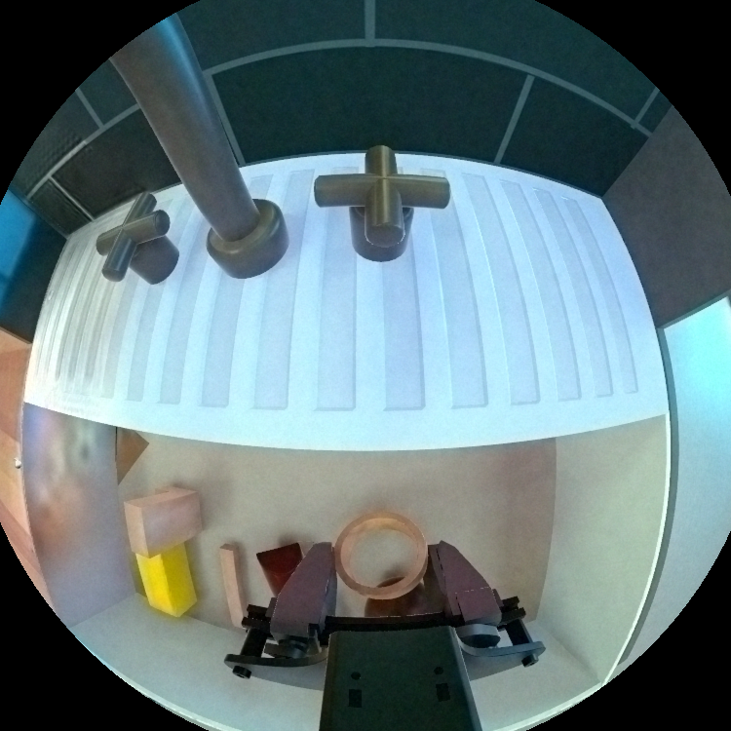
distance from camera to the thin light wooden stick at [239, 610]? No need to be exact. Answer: Depth: 0.12 metres.
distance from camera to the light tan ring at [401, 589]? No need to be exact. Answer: Depth: 0.08 metres.
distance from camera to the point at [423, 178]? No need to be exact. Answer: Depth: 0.06 metres.
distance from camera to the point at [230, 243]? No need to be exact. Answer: Depth: 0.07 metres.
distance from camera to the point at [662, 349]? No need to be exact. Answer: Depth: 0.07 metres.
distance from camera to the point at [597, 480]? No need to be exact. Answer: Depth: 0.11 metres.
